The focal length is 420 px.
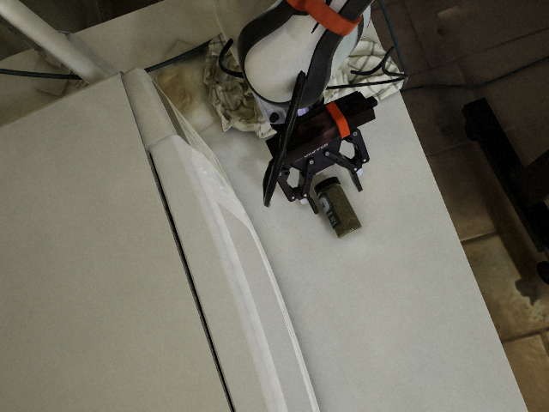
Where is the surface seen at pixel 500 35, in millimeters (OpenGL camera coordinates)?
(809, 609, -1518)

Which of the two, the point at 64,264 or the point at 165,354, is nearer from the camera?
the point at 165,354

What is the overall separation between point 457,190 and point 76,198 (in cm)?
127.3

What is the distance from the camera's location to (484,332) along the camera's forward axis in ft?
2.06

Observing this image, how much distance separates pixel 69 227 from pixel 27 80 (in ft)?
1.96

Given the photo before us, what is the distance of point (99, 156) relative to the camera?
451mm

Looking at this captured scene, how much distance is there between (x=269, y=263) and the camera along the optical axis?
0.70m

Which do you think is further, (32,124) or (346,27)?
(32,124)

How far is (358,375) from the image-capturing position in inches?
25.32

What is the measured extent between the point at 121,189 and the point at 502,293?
127.2 centimetres

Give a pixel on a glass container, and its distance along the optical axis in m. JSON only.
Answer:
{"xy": [346, 215], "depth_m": 0.659}

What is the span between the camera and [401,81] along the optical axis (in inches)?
29.06

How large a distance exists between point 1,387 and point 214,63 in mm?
588

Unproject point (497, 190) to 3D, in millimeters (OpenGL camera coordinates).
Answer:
(735, 52, -1396)

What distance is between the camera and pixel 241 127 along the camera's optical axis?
0.75m

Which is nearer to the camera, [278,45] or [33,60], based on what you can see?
[278,45]

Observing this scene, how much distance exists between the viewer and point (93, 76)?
681 mm

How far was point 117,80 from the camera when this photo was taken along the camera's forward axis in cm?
46.8
